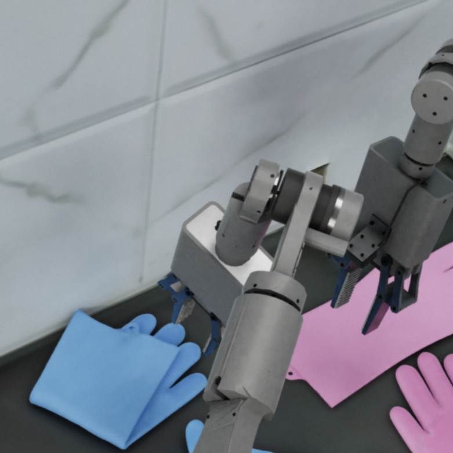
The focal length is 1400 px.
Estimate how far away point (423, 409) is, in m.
1.61
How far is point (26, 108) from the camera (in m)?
1.32
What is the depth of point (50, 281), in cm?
153.1
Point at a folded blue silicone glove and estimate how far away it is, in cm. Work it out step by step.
Pixel: (135, 399)
Edge pixels: (59, 339), (184, 404)
Span in pixels = sqrt((184 - 59)**2 + (404 - 339)**2) = 141 px
Actual span ~ 15.8 cm
Depth = focal length * actual span / span in pixels = 1400 * 15.8 / 141 = 156.9 cm
